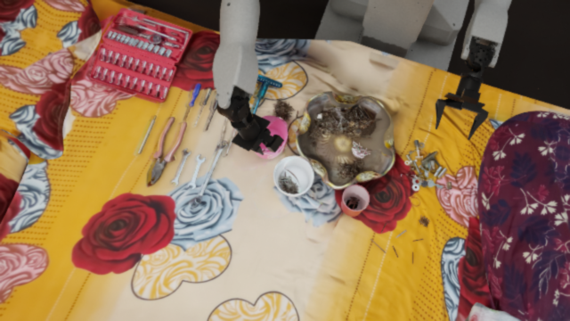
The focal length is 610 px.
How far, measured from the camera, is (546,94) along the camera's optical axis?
2.506 m

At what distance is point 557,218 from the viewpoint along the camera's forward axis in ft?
5.346

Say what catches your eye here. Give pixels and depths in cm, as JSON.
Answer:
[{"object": "red socket set case", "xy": [142, 61], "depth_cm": 189.1}, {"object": "large ornate metal bowl", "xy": [342, 146], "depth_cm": 186.0}, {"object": "white plastic cup", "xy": [298, 169], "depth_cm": 183.1}, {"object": "red plastic cup", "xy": [348, 193], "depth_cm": 177.3}, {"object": "pliers", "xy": [158, 168], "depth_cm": 180.0}]

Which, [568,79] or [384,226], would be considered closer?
[384,226]

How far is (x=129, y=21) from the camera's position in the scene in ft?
6.322

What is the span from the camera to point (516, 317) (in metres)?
1.545

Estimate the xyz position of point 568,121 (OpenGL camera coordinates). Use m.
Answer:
(0.835, 0.114, -1.809)

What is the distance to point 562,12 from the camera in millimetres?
2637

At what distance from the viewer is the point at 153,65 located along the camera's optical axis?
6.211 ft

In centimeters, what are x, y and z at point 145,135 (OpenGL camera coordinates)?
(-41.5, 7.5, -182.9)

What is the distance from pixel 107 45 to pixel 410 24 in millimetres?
947

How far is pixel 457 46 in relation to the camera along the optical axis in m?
2.563

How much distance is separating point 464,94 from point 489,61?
144mm

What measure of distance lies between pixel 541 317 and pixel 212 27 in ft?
5.508

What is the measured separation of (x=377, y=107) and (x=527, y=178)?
0.479 metres

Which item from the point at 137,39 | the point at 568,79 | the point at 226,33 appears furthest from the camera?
the point at 568,79

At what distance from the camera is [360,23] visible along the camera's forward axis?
2303mm

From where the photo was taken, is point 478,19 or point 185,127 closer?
point 478,19
